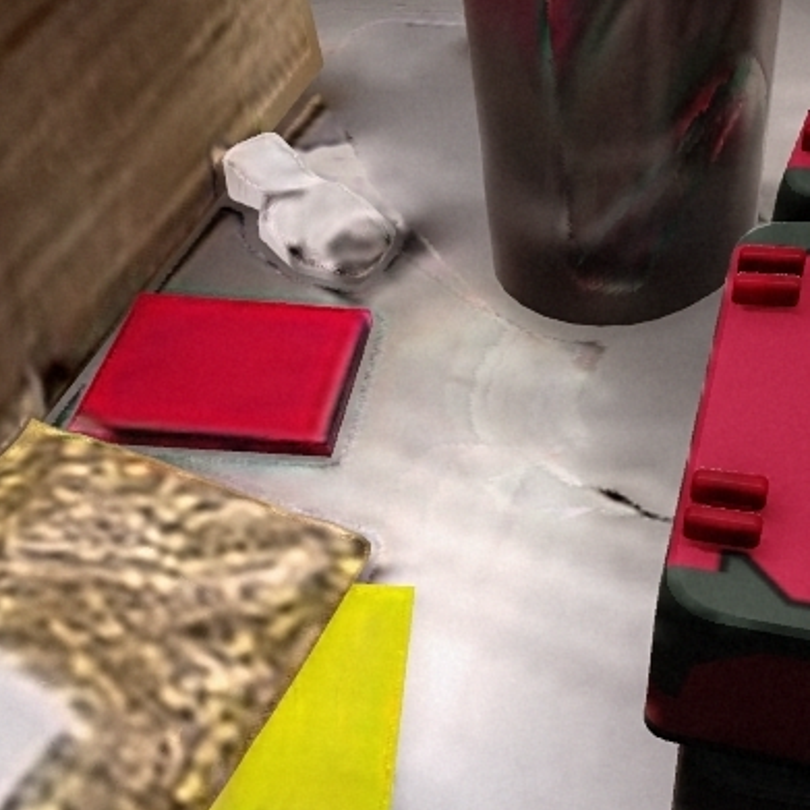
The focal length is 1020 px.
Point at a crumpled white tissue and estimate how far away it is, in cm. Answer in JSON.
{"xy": [295, 226], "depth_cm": 44.5}
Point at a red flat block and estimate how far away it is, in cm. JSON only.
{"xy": [224, 382], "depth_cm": 40.9}
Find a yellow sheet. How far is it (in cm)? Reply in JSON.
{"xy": [330, 742], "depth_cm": 30.8}
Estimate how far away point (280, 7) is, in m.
0.502
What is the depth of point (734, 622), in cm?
16.0
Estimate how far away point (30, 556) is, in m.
0.351
